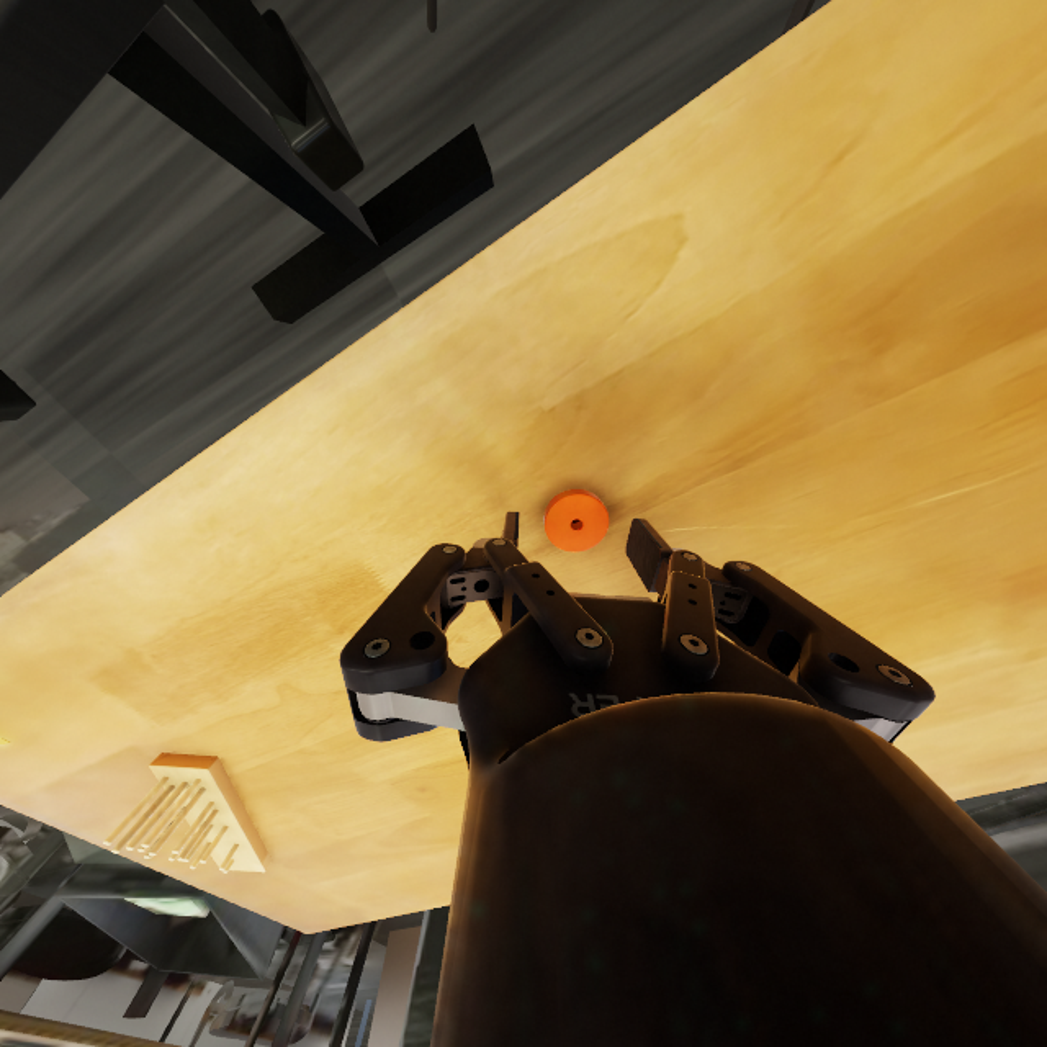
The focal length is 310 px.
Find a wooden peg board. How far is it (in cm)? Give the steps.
Position in the image: (205, 789)
Edge pixels: (185, 861), (200, 756)
Size in pixels = sqrt((200 - 185)^2 + (861 - 756)^2) = 106 px
Real size ≈ 9.2 cm
Distance from the camera = focal length * real size / size in pixels = 310 * 9.2 / 106 = 26.9 cm
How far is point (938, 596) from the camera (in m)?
0.20
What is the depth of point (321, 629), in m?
0.22
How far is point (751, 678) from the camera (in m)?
0.07
